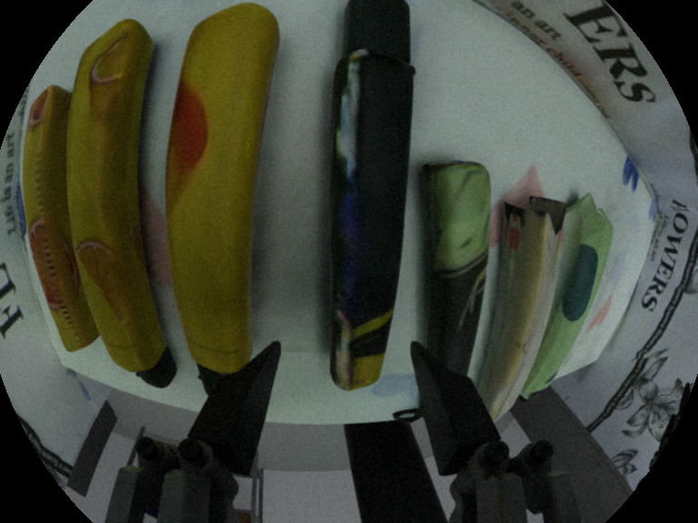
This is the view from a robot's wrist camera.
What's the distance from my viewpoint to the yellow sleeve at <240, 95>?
~8.3 cm
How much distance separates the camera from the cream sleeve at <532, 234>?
~14.2 cm
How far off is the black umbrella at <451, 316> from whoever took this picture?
~15.3 cm
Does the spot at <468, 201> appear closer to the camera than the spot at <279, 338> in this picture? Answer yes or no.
yes
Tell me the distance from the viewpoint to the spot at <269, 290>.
~16.7 cm
